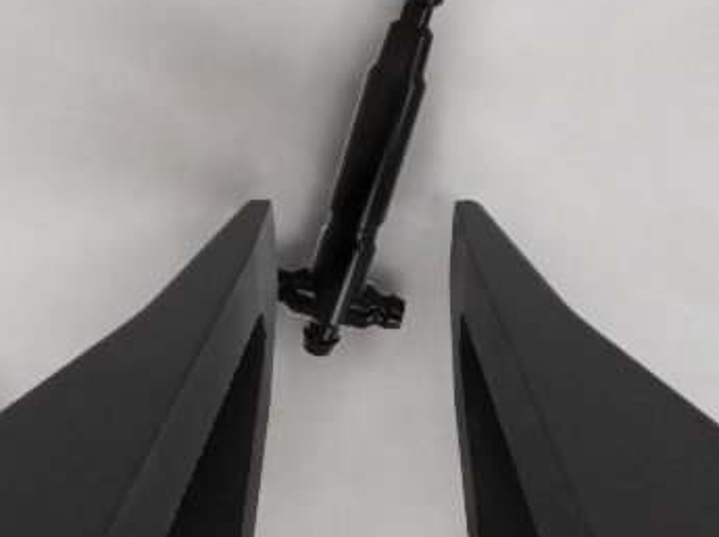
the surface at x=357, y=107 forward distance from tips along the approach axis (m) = 0.010
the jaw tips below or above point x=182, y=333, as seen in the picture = above
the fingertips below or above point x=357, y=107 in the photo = below
